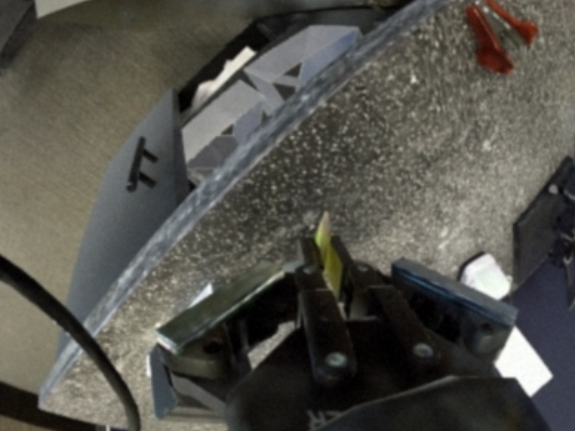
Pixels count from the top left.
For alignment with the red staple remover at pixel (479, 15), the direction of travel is right.
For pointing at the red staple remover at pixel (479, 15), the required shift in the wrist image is up.
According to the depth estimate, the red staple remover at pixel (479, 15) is 12.3 centimetres from the camera.
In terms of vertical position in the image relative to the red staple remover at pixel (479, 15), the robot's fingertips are further down.
